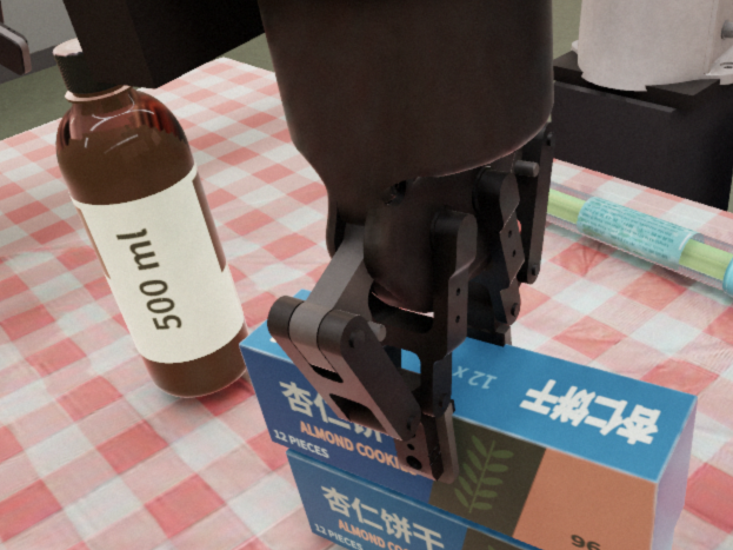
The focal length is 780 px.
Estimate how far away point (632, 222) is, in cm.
51.5
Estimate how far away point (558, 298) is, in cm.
50.9
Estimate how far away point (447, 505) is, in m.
0.297
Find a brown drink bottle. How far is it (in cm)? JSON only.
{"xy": [138, 199], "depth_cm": 38.4}
